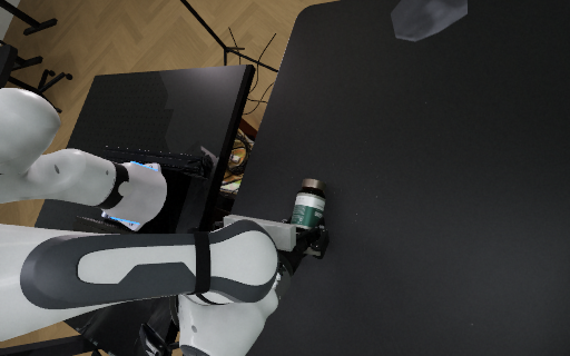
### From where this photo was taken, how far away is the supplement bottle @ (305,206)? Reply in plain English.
Along the camera's viewing axis, the supplement bottle @ (305,206) is 62.5 centimetres out.

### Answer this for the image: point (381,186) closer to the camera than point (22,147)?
nope

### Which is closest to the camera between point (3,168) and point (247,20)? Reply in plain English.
Checking point (3,168) against point (247,20), the one with less depth is point (3,168).

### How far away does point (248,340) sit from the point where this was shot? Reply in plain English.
In camera coordinates, point (248,340) has a depth of 40.7 centimetres.

